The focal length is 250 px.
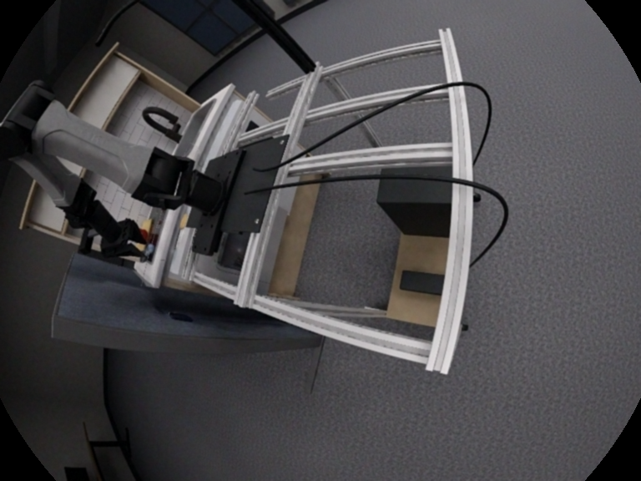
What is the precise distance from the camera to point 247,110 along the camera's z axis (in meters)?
0.509

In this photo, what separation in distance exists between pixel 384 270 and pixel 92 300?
0.930 meters

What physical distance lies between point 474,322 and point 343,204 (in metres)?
0.711

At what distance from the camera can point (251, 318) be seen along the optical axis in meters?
0.947

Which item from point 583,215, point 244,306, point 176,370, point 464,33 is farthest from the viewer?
point 176,370

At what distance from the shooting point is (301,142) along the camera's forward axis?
1.361m

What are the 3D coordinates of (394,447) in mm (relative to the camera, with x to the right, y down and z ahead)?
(265, 741, 636)

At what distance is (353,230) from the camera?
1003 mm

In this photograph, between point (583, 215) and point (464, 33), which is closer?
point (583, 215)

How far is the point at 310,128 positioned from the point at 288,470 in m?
1.847

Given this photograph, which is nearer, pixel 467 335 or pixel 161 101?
pixel 467 335

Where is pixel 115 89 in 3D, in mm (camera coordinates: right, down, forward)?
(-669, -492, 495)

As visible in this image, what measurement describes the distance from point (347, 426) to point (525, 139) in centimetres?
131.4

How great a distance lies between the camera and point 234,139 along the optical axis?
1.622 ft

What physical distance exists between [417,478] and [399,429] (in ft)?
0.780

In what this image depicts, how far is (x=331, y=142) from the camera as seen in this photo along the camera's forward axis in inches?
48.16

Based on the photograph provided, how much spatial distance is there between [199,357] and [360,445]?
1.163 metres

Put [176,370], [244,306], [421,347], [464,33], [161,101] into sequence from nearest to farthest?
[421,347], [244,306], [161,101], [464,33], [176,370]

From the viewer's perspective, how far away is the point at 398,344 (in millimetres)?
214

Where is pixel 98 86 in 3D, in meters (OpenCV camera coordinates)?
(-0.707, -0.491, 0.442)

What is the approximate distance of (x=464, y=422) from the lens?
548 millimetres

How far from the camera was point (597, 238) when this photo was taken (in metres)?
0.444

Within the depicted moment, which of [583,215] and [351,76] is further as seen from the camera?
[351,76]
